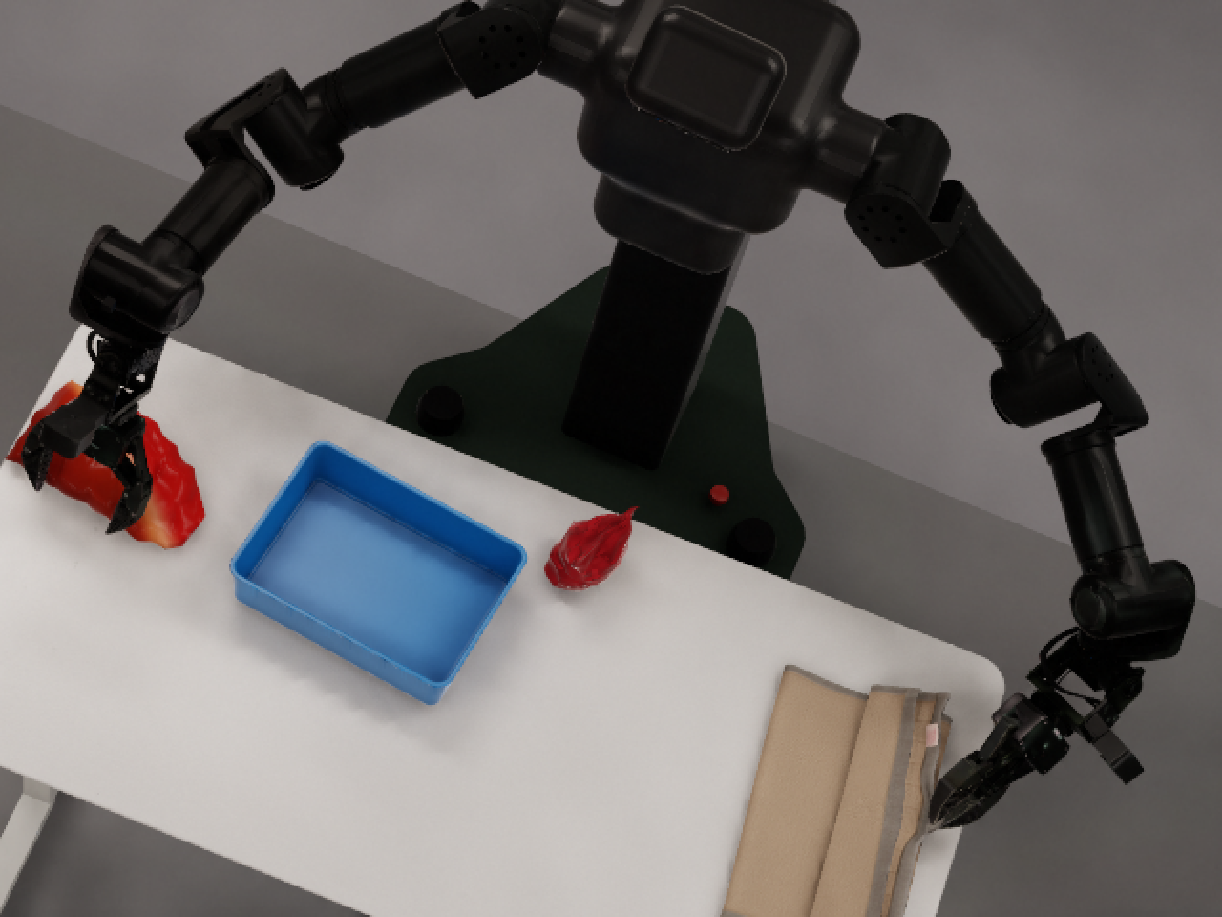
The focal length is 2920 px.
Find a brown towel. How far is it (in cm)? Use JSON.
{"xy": [863, 805], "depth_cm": 332.4}
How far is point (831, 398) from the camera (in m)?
4.591
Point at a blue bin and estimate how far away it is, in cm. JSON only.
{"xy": [338, 541], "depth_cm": 343.9}
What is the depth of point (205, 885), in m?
4.042
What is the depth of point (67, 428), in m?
3.186
